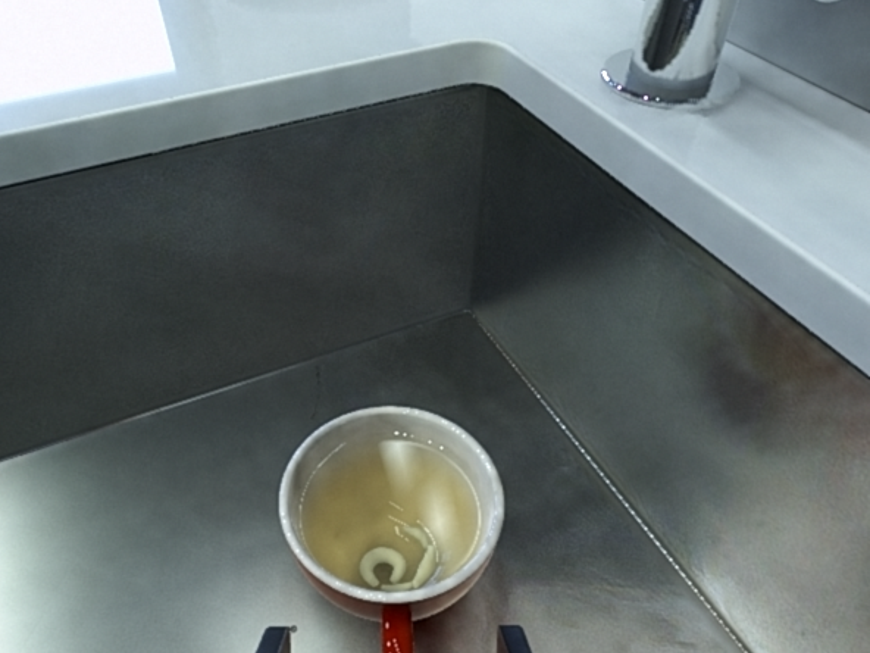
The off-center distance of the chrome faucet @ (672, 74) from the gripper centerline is 0.11 m right.
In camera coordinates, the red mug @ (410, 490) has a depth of 0.29 m.
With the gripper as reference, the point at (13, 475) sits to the left.
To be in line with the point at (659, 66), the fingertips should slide 0.10 m right.
